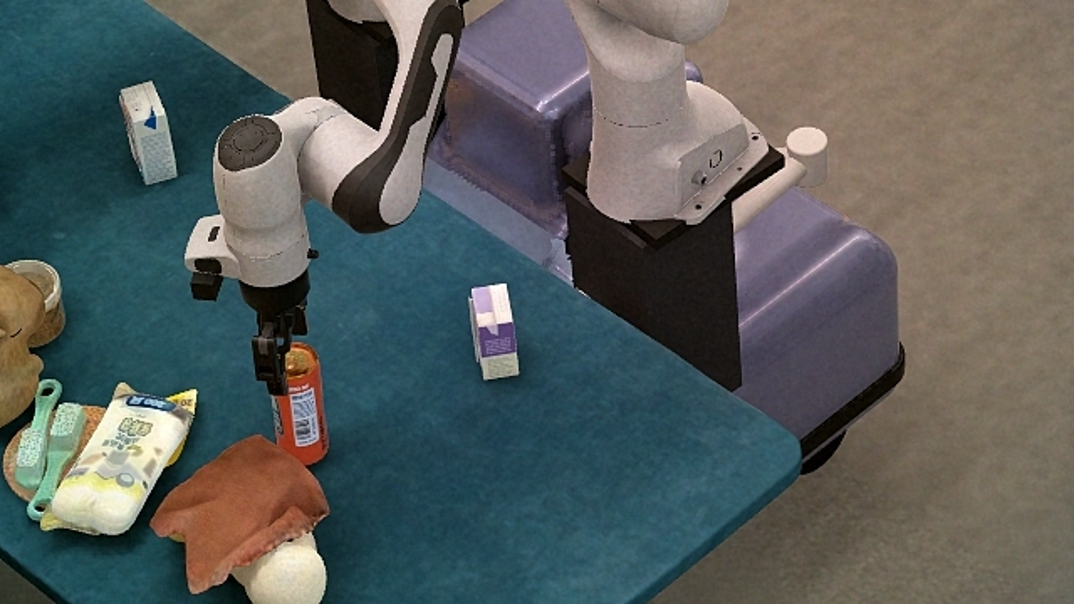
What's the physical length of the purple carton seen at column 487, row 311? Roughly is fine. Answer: Estimated 0.1 m.
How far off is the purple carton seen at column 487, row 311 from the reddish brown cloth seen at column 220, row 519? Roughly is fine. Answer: ~0.4 m
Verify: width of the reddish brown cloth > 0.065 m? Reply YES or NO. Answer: YES
